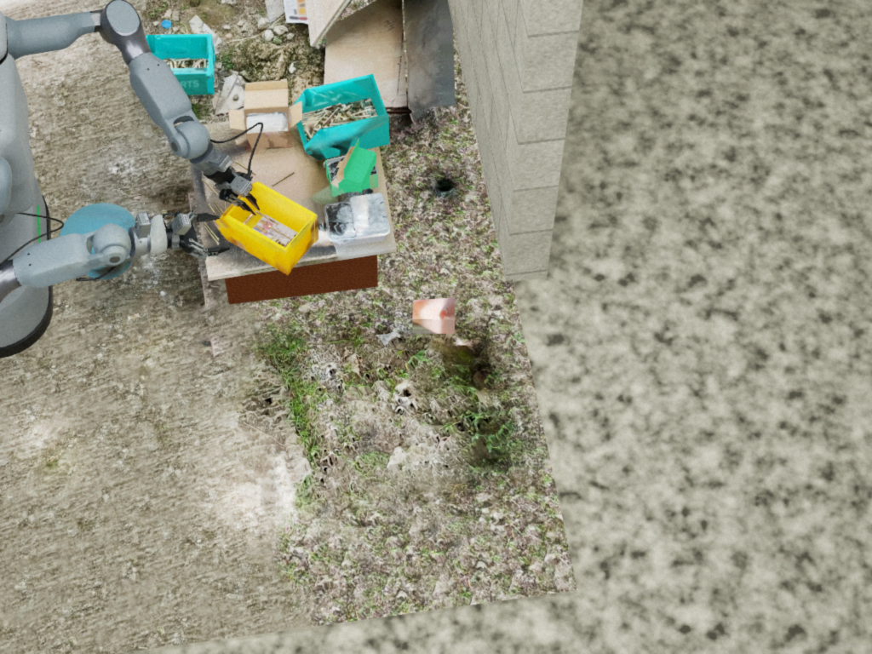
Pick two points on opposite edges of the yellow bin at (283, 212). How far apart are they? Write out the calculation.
Actual size ≈ 17.8 cm
Edge pixels: (252, 254), (286, 197)
Apparent size = sqrt((286 - 252)^2 + (254 - 197)^2) = 66 px
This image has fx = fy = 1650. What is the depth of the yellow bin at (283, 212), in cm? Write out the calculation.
Distance = focal length * actual size / apparent size = 1650 * 17.8 / 66 = 445.0 cm
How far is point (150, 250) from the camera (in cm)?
417.6
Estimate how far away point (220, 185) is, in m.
4.330
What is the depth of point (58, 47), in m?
4.194
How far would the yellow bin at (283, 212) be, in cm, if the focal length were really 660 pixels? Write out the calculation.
Distance = focal length * actual size / apparent size = 660 * 17.8 / 66 = 178.0 cm
